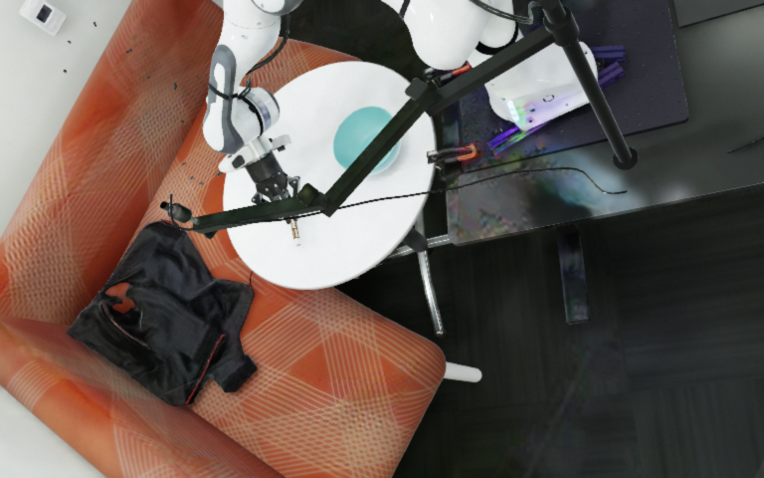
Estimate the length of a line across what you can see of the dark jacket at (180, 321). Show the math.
True size ~ 36.6 cm
Edges: (138, 383), (213, 276)
Size in pixels = sqrt((213 - 138)**2 + (383 - 276)**2) = 131 px
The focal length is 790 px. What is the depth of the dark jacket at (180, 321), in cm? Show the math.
Depth = focal length * true size / size in pixels = 790 * 36.6 / 131 = 220.7 cm
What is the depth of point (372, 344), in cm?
206.1
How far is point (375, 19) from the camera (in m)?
2.98
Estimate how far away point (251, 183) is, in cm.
206.1
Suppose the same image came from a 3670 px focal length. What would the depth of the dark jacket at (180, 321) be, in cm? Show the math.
Depth = focal length * true size / size in pixels = 3670 * 36.6 / 131 = 1025.4 cm
